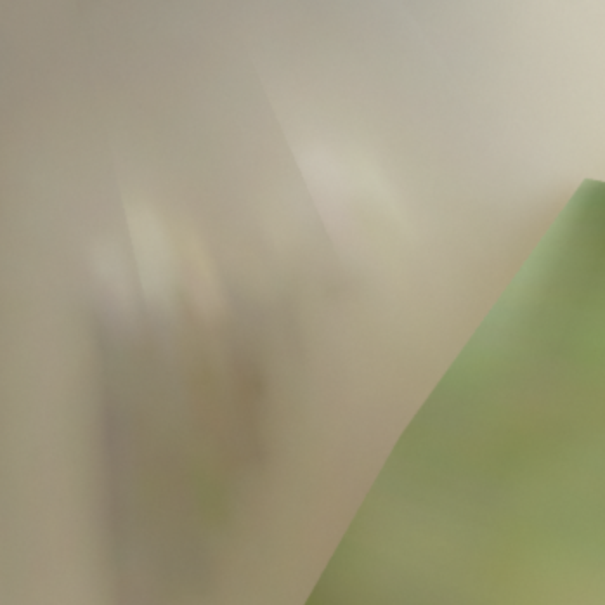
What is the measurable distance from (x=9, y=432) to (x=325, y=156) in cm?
1.3

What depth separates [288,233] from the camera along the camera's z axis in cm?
2.8

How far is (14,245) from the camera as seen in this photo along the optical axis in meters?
0.027

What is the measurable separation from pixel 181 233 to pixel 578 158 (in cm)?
1.2

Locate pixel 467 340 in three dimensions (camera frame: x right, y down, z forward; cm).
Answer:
(0.5, 0.1, 2.7)

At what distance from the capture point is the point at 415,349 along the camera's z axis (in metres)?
0.027

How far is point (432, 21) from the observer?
0.028 m

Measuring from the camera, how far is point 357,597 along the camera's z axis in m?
0.026

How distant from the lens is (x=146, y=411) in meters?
0.027

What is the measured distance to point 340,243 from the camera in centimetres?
2.8

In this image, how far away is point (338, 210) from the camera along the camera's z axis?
0.028 m

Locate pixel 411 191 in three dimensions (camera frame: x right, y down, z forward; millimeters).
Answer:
(3, -3, 28)

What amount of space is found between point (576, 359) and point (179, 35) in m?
0.015

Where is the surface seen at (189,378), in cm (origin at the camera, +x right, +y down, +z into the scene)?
(-0.3, 0.2, 2.7)

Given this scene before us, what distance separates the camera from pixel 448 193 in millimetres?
28
